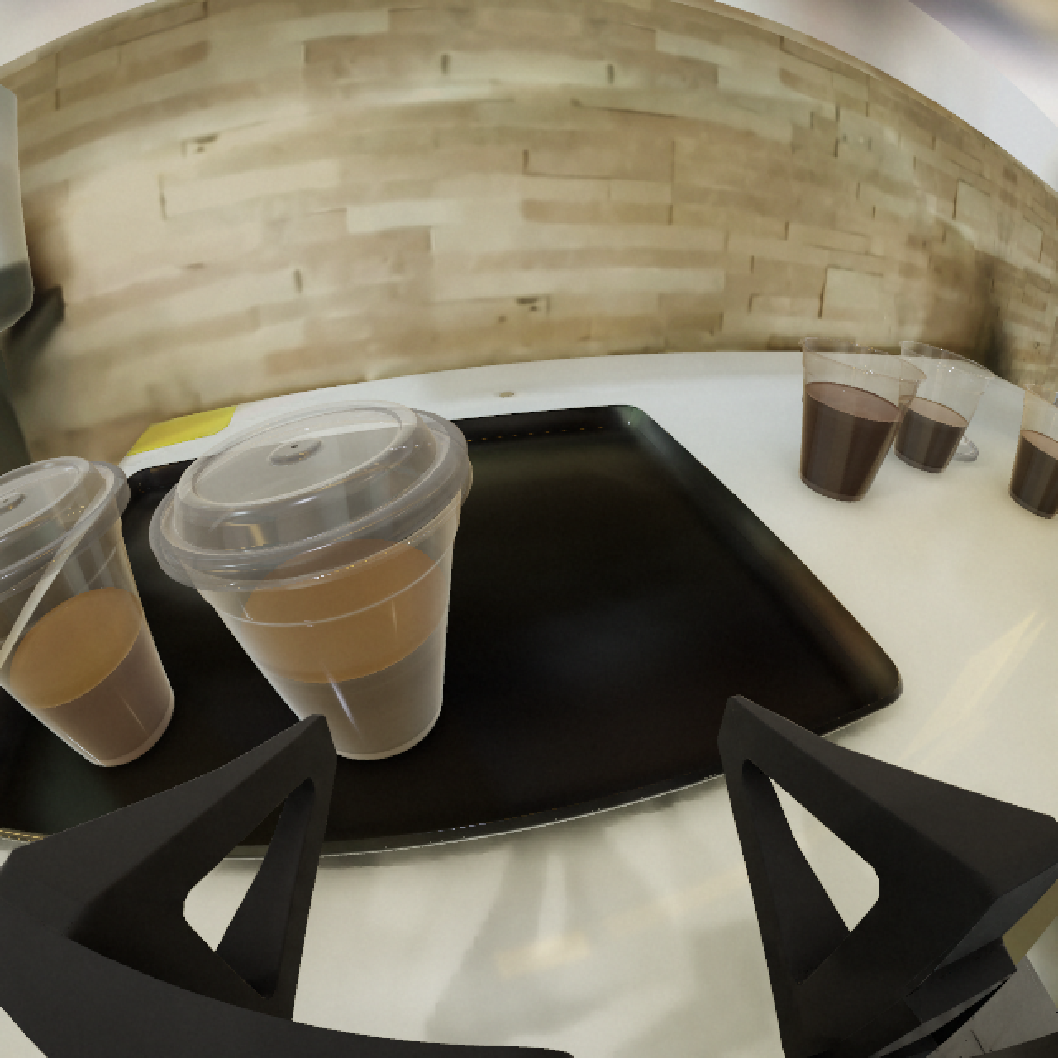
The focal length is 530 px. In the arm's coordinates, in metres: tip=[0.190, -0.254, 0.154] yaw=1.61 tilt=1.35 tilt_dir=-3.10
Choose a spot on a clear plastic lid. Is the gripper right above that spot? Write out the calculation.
Clear plastic lid: pixel (321, 491)
Going straight down, the gripper lands at: (528, 851)
Gap right in the image ~ -0.044 m
Gap up in the image ~ 0.029 m
Image right, in the arm's axes = (cos(yaw), sin(yaw)) = (cos(1.61), sin(1.61)) = (-0.039, 0.999)
Image up, in the arm's axes = (-sin(yaw), cos(yaw)) = (-0.999, -0.039)
Move = gap right * image right + gap up * image up = -0.044 * (-0.039, 0.999) + 0.029 * (-0.999, -0.039) = (-0.027, -0.045) m
New position = tip + move = (0.190, -0.254) + (-0.027, -0.045) = (0.163, -0.299) m
Distance to move = sqrt((-0.027)**2 + (-0.045)**2) = 0.052 m
Lined up (within 0.02 m)? 0.052 >= 0.02, so no
